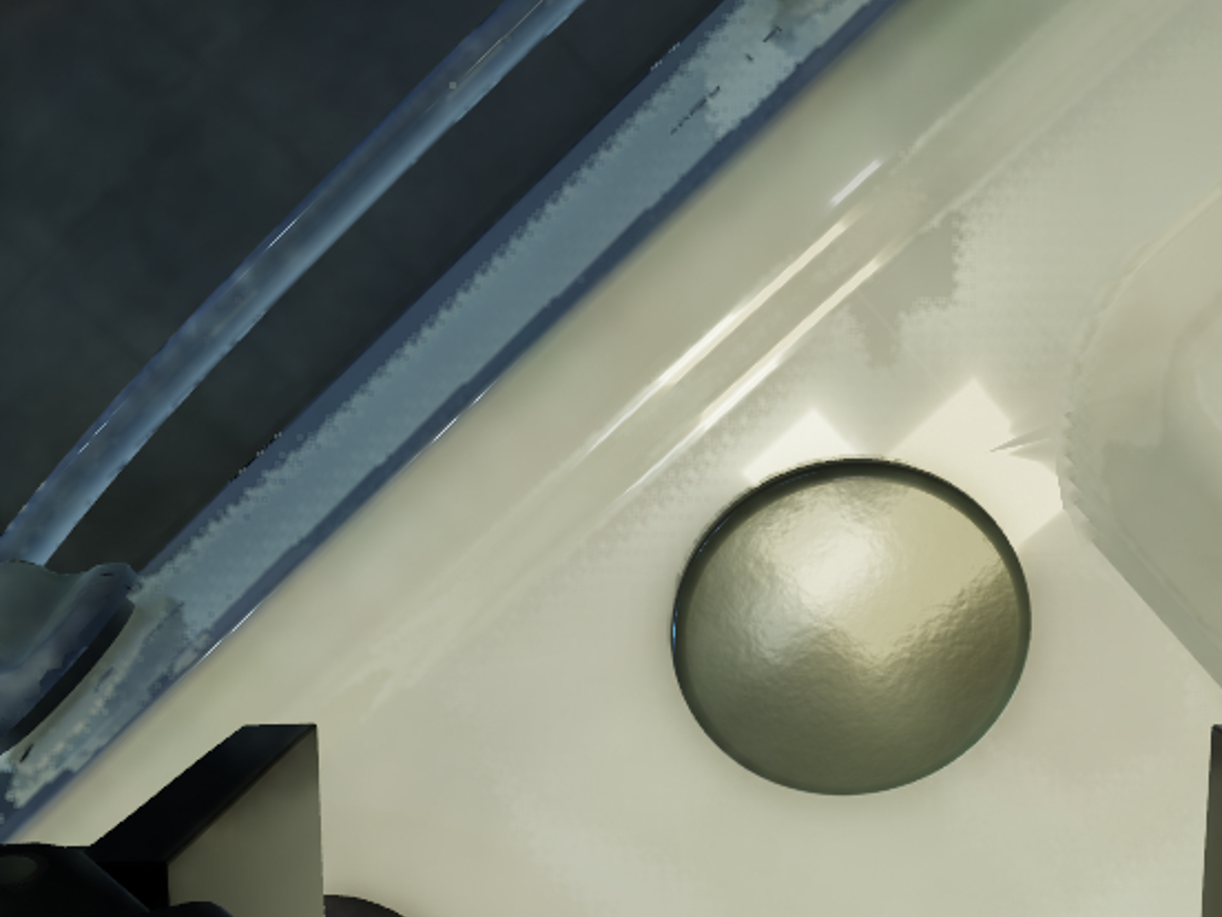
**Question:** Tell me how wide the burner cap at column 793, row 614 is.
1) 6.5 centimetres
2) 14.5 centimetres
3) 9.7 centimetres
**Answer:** 1)

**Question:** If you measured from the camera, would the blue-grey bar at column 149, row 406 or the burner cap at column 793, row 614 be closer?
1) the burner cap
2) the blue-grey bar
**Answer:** 1)

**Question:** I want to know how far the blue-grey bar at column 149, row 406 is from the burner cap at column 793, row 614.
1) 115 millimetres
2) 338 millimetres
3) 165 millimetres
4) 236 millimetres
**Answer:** 4)

